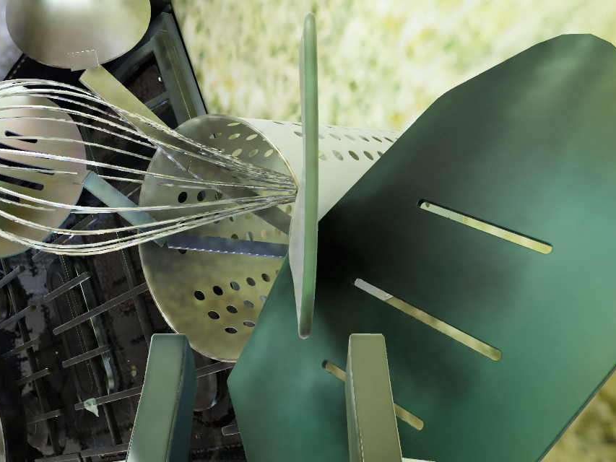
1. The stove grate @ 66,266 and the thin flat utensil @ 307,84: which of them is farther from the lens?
The stove grate
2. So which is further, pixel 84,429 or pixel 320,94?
Pixel 84,429
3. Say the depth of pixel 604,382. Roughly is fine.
13 cm
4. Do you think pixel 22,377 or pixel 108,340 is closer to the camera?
Pixel 108,340
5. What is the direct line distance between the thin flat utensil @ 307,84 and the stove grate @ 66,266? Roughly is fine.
62 cm
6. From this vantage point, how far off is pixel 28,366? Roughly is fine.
86 cm
